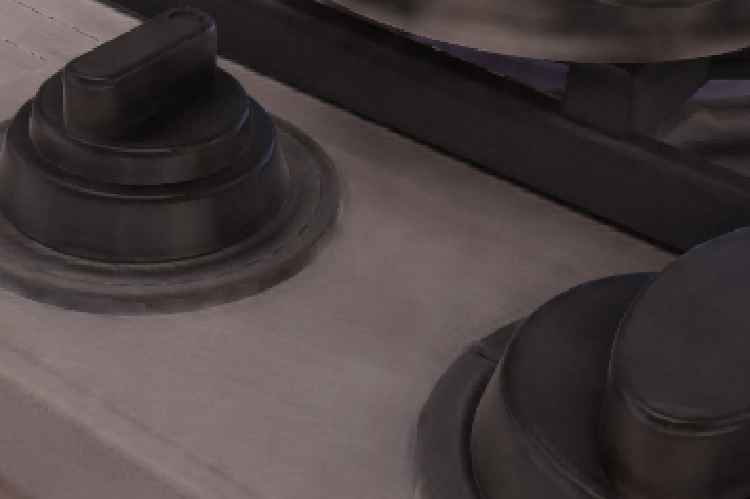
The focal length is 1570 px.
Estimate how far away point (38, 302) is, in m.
0.178
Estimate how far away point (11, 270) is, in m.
0.180
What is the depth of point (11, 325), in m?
0.174
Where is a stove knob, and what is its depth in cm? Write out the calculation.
Location: (95, 152)
Edge pixels: (12, 227), (254, 99)
Apparent size = sqrt((254 - 12)^2 + (227 - 99)^2) = 274 px
True size ≈ 3.2 cm
Depth = focal length * true size / apparent size = 1570 * 3.2 / 274 = 18.3 cm
